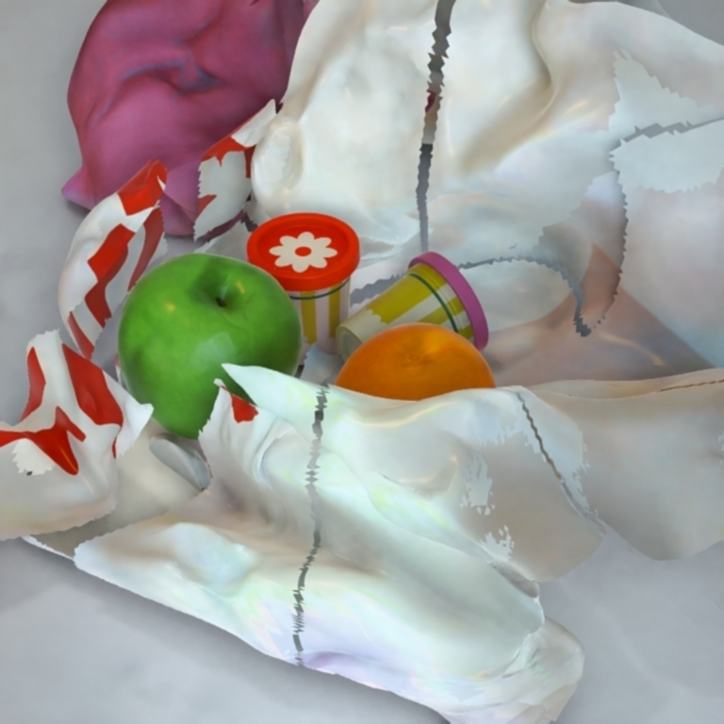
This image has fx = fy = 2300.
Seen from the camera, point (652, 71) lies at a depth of 103.2 cm.
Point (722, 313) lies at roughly 102.7 cm from the camera.
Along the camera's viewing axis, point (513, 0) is 106.3 cm out.
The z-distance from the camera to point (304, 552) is 90.7 cm.
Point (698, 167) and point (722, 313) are 6.6 cm apart.
